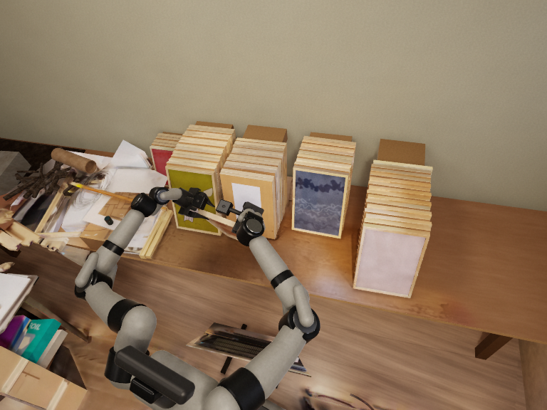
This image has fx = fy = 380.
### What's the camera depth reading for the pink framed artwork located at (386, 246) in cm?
127 centimetres

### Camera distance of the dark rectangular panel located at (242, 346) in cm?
165 centimetres

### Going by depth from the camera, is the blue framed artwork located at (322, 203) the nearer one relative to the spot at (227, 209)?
no

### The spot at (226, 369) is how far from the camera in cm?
204 centimetres

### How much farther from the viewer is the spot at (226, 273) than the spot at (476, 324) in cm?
21 centimetres

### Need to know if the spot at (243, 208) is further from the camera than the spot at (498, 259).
no

